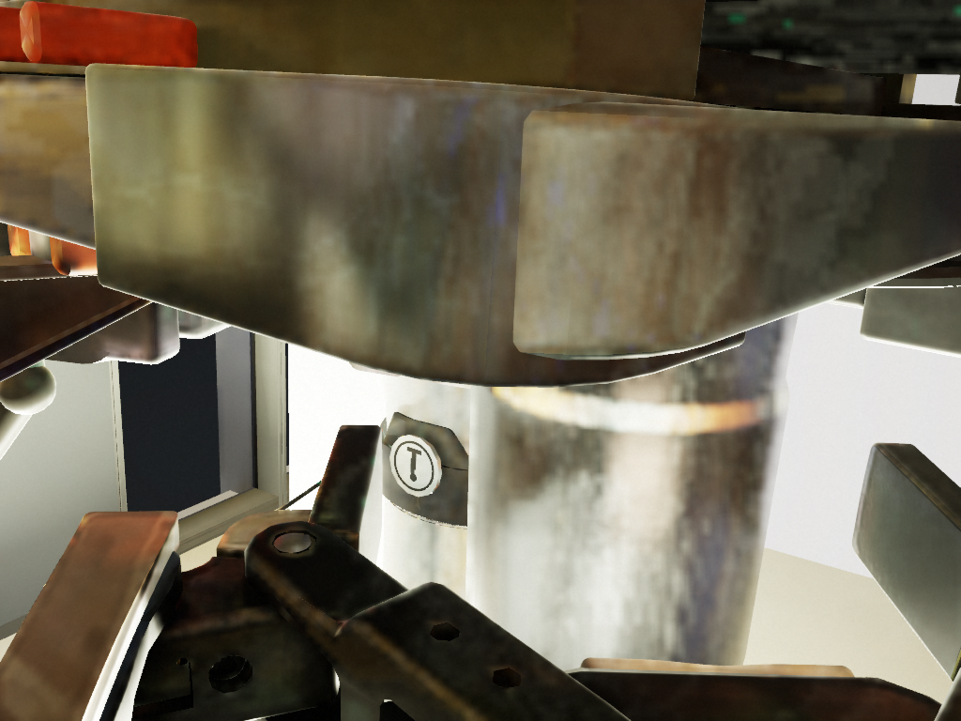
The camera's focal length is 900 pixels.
The left/right displacement of the spot at pixel 31,262 relative to the tool tip is 11.5 cm left.
Relative to the jaws and in their own frame, the spot at pixel 429,72 is 3.4 cm left, 6.9 cm up and 0.7 cm forward.
To aim the arm at the spot at pixel 5,244, jog it 14.8 cm left and 2.4 cm up.
The axial distance from the jaws to the spot at pixel 5,244 is 7.7 cm.
